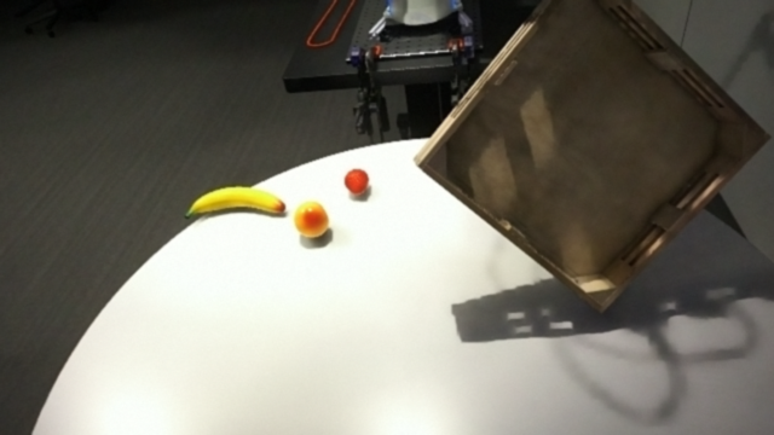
(1) what's the real distance the yellow banana located at column 224, row 197 to the round fruit located at column 315, row 222
Reply in plain English.
Solution: Estimated: 21.6 centimeters.
(2) Hey, how wide's the round fruit located at column 315, row 222? Reply in plain English.
Solution: About 5.5 centimeters across.
(3) Compare the depth of the wooden box located at column 539, row 148 and the round fruit located at column 315, row 222. Which is farther? Reply in plain English.
Solution: I think the round fruit.
